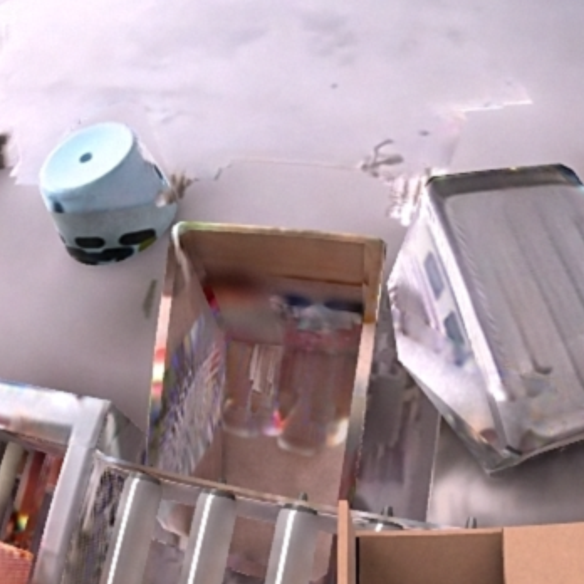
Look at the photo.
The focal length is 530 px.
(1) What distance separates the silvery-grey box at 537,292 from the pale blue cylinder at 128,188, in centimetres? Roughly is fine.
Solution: 85 cm.
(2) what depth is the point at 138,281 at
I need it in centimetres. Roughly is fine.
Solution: 113 cm.
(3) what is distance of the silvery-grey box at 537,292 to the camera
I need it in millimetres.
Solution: 508 mm.
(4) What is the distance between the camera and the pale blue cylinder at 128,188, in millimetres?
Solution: 1070 mm.
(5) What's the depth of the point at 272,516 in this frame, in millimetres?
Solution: 355 mm.
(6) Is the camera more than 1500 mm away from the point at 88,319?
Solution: No.
